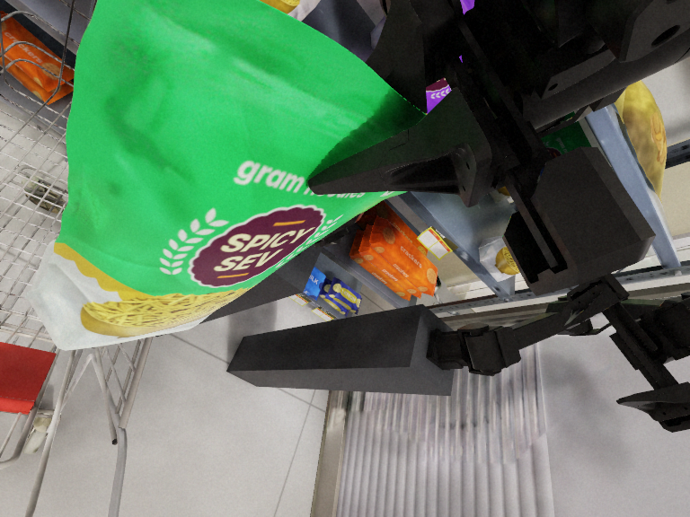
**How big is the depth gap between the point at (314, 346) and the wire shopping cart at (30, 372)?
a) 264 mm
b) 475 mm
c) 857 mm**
b

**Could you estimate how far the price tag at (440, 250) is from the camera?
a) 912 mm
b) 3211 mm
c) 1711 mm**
a

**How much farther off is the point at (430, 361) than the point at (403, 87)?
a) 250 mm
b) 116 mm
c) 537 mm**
c

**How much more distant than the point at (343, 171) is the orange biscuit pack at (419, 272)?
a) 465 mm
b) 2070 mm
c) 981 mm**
c

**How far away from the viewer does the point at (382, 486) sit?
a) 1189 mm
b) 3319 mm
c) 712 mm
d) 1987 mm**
a

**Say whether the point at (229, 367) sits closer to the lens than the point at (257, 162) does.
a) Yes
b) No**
b

